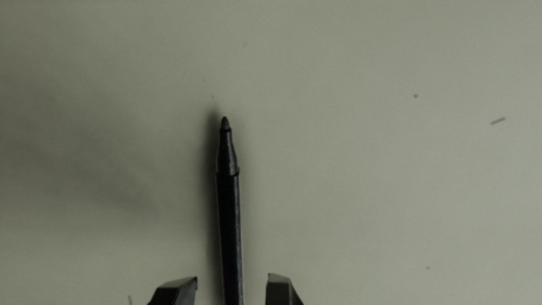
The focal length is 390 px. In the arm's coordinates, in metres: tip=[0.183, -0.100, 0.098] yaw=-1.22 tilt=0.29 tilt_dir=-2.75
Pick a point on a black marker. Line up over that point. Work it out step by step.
Black marker: pixel (230, 277)
Where the gripper would land: (239, 254)
Error right in the picture ≈ -0.005 m
Error up in the picture ≈ -0.013 m
Picture right, in the arm's axes = (cos(yaw), sin(yaw)) = (cos(-1.22), sin(-1.22)) = (0.344, -0.939)
Picture up, in the arm's axes = (-sin(yaw), cos(yaw)) = (0.939, 0.344)
Move = error right * picture right + error up * picture up = -0.005 * (0.344, -0.939) + (-0.013) * (0.939, 0.344) = (-0.014, 0.000) m
New position = tip + move = (0.183, -0.100) + (-0.014, 0.000) = (0.169, -0.100) m
Distance to move = sqrt((-0.014)^2 + 0.000^2) = 0.014 m
Lined up to begin with (within 0.02 m)? 0.014 < 0.02, so yes
